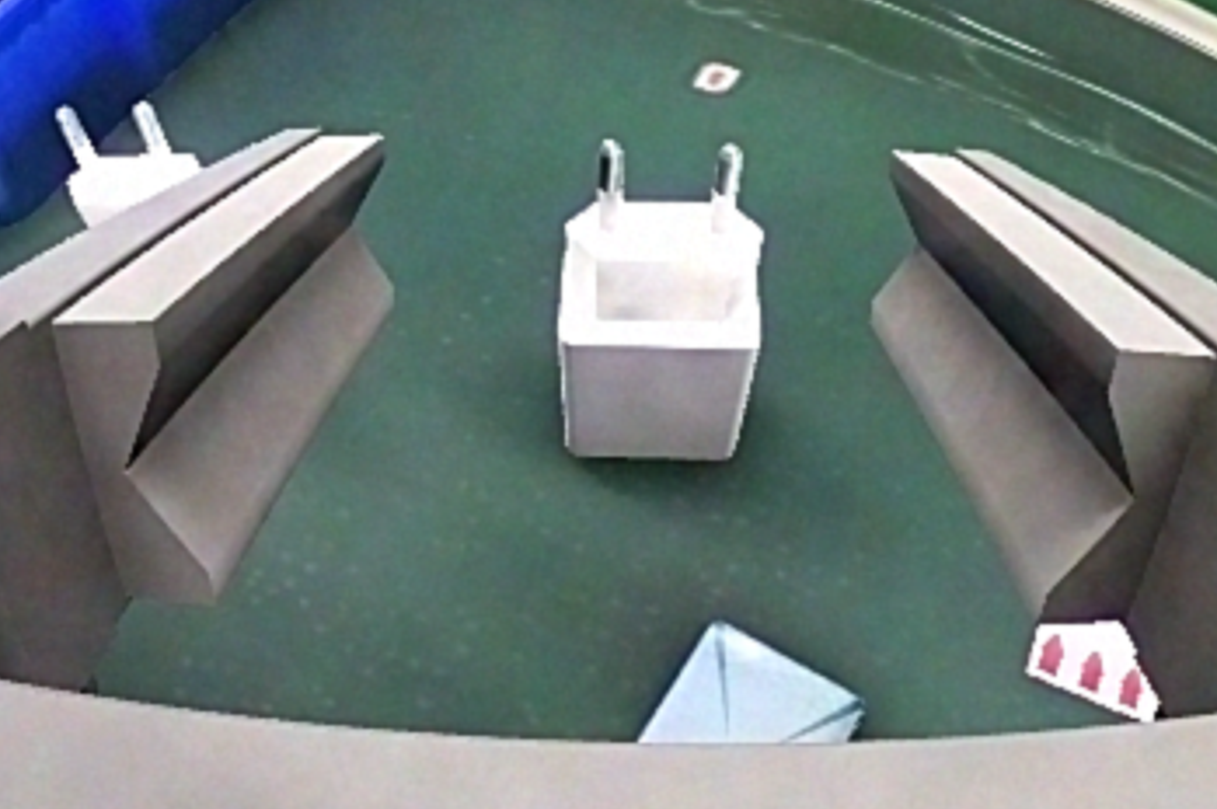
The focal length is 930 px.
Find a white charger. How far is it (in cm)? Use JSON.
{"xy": [660, 381], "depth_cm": 17.9}
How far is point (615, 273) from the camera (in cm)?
16.0
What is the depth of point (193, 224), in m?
0.066
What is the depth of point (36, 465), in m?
0.047
